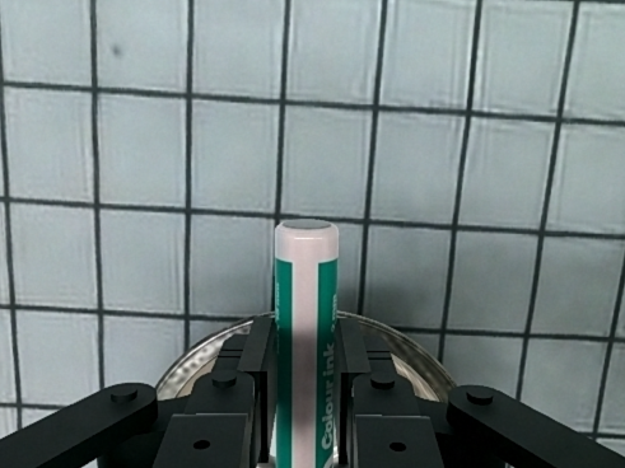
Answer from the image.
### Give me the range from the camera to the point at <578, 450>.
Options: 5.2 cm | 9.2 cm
9.2 cm

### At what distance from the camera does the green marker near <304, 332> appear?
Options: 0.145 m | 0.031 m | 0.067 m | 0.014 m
0.145 m

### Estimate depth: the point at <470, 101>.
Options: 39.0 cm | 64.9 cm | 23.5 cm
23.5 cm

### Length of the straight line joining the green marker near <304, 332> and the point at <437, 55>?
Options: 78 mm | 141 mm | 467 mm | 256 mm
141 mm

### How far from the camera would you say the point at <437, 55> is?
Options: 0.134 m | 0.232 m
0.232 m

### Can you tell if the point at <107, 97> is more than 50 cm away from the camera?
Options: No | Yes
No

